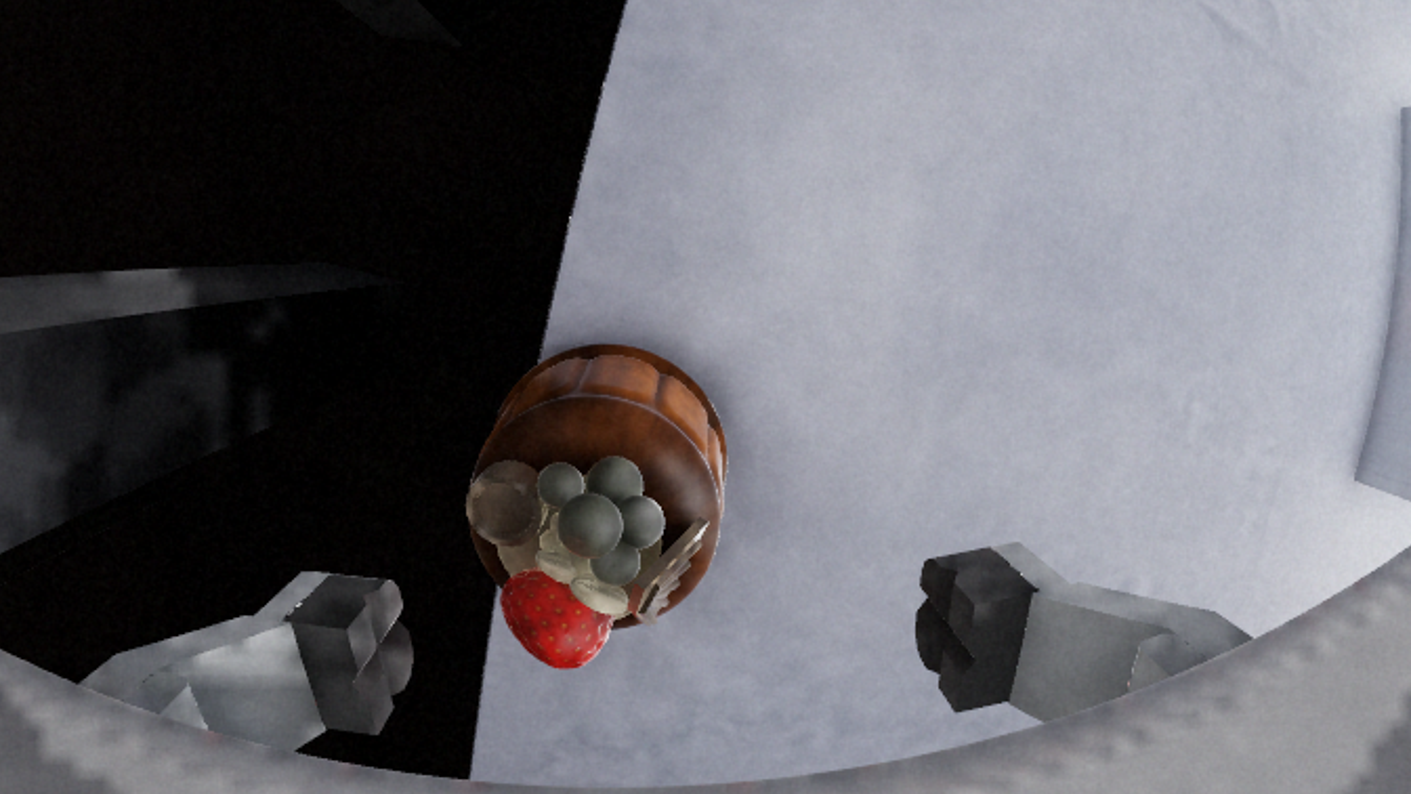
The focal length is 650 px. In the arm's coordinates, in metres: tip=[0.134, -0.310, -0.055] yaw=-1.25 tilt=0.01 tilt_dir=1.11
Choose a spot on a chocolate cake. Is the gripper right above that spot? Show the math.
Chocolate cake: pixel (572, 479)
Going straight down, the gripper lands at: (661, 568)
Offset right in the image ≈ -0.014 m
Offset up in the image ≈ 0.016 m
Image right, in the arm's axes = (cos(yaw), sin(yaw)) = (cos(-1.25), sin(-1.25)) = (0.315, -0.949)
Image up, in the arm's axes = (-sin(yaw), cos(yaw)) = (0.949, 0.315)
Move = offset right · image right + offset up · image up = -0.014 · (0.315, -0.949) + 0.016 · (0.949, 0.315) = (0.011, 0.018) m
Goal = tip + move = (0.134, -0.310) + (0.011, 0.018) = (0.145, -0.292) m
Distance to move = √(0.011² + 0.018²) = 0.021 m
Lined up (within 0.02 m)? 0.021 ≥ 0.02, so no
